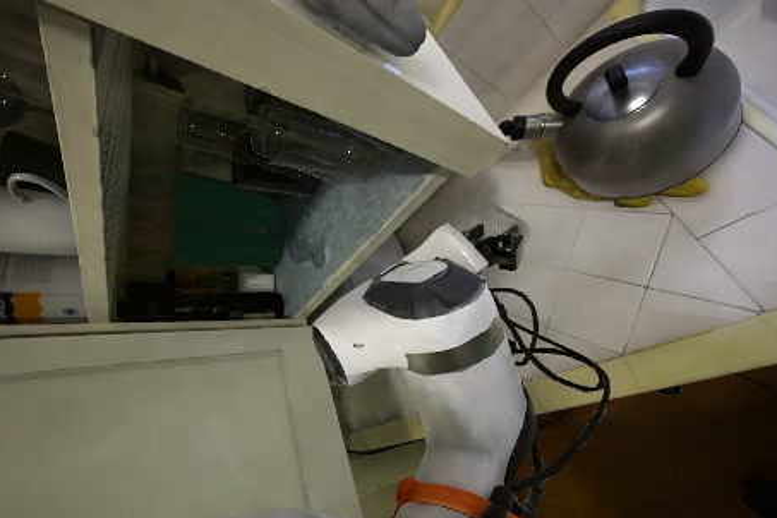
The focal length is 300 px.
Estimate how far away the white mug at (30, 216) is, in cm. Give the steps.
Actual size ≈ 10.1 cm
Opposite edges: (30, 173), (30, 253)
Size in the image = 253 − 173 = 80 px
Distance = focal length × actual size / size in the image = 300 × 10.1 / 80 = 37.9 cm
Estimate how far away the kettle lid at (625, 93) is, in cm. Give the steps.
Actual size ≈ 5.9 cm
Opposite edges: (611, 65), (633, 109)
Size in the image = √((633 − 611)² + (109 − 65)²) = 49 px
Distance = focal length × actual size / size in the image = 300 × 5.9 / 49 = 36.1 cm
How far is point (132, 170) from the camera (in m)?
0.57
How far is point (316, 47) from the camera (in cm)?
17.3
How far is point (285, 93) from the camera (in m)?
0.19
